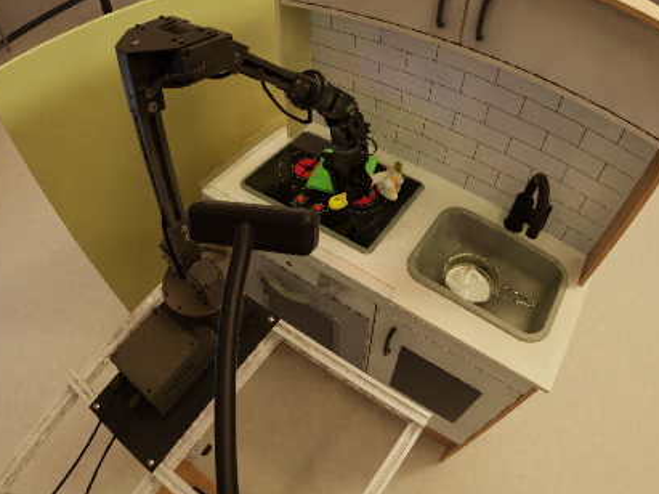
Compare the depth of pixel x=611, y=472 and the silver pan @ x=470, y=281; which is closer to the camera?
silver pan @ x=470, y=281
In terms of depth, which comes first from the camera: the grey door @ x=403, y=358 or pixel x=517, y=469?
grey door @ x=403, y=358
Depth order question: does pixel x=347, y=465 come after pixel x=148, y=111 going away from the camera? Reply YES or NO.
YES.
How far is pixel x=260, y=76 from me, looking through this camera, in millimetres? Digits only.
384
Next, the distance between the grey door @ x=403, y=358 and the silver pan @ x=470, y=281. Report lengths in millimetres. Digits only.
180
Is pixel x=21, y=313 more than 700mm from where the picture was taken? Reply YES or NO.
YES.
quick q: pixel x=547, y=427 under 500mm from the cam? Reply YES or NO.
NO.
Say how far pixel x=148, y=111 is from pixel x=21, y=313. Report lengths in millimetres. Digits only.
1558
